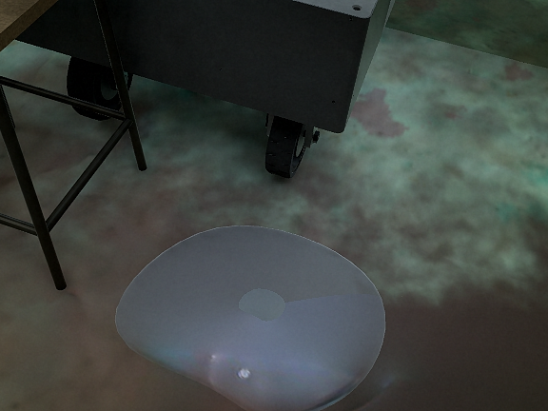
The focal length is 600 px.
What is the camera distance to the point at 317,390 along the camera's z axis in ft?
2.387

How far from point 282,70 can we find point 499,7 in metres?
0.967

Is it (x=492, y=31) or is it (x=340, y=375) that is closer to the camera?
(x=340, y=375)

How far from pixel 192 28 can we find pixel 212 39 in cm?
3.1

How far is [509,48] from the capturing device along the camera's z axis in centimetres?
141.7

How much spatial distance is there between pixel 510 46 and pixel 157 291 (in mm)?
1082

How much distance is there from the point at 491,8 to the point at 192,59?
3.261 ft

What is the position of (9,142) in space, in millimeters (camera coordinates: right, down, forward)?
(-308, -74, 693)

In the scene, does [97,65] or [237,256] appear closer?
[237,256]

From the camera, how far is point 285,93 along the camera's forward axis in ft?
2.808

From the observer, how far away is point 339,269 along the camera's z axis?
835mm

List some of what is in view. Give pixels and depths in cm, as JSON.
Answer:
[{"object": "pale grey rounded blob", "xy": [311, 353], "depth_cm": 73.9}]

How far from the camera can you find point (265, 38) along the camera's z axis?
799 millimetres

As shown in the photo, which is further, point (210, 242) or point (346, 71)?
point (210, 242)

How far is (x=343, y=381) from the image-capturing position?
74.0 centimetres

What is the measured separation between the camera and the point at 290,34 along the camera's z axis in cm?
78.2

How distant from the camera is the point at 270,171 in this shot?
40.05 inches

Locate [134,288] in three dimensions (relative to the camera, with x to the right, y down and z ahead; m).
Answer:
(-0.188, 0.112, 0.801)
